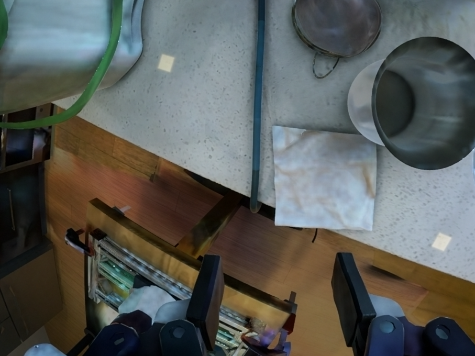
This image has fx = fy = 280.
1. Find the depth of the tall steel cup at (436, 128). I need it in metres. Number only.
0.21
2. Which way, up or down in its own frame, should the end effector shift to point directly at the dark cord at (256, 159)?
down
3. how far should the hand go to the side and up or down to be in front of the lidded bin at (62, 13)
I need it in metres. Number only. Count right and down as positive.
(-0.21, -0.16)
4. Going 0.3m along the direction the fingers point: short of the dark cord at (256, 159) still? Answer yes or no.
no
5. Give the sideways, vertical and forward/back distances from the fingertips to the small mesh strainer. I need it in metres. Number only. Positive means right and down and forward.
(0.06, -0.14, 0.17)
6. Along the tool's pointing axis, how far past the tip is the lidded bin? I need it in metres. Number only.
0.13
